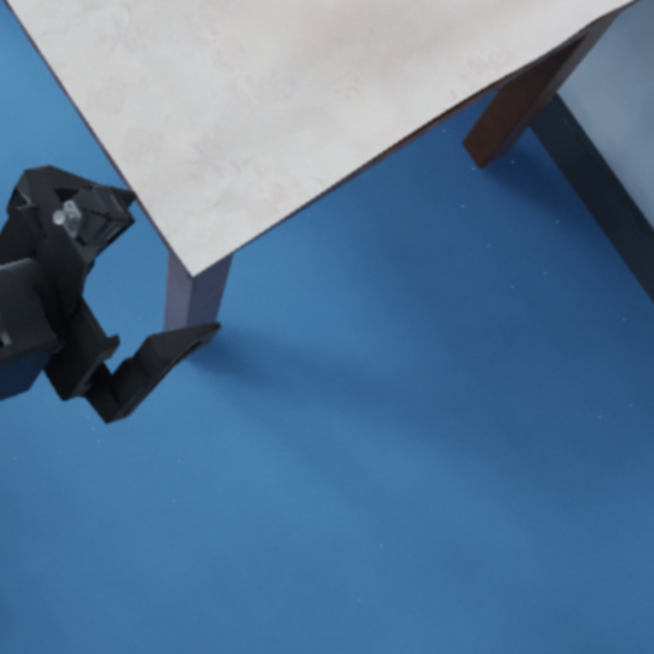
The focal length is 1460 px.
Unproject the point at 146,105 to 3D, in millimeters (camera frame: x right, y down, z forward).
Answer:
(-131, -160, 1055)

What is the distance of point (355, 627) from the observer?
1586 mm

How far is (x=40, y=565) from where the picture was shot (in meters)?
1.558

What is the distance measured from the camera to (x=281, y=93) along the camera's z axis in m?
1.065

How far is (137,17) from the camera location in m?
1.070

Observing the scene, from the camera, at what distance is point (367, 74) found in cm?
107.6

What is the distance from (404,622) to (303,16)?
29.85 inches

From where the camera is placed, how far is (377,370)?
163.9 centimetres

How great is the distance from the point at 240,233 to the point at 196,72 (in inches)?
5.01

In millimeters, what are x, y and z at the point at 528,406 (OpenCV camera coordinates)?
(226, 89, 1652)

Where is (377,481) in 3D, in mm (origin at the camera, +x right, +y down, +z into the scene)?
(56, 170, 1617)

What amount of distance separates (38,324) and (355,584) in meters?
0.854

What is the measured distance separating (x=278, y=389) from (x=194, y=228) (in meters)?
0.602

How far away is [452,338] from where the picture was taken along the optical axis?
1.656 metres

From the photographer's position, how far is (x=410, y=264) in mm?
1665

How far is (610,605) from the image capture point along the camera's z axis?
5.325 ft

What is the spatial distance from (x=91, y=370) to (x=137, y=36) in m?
0.329
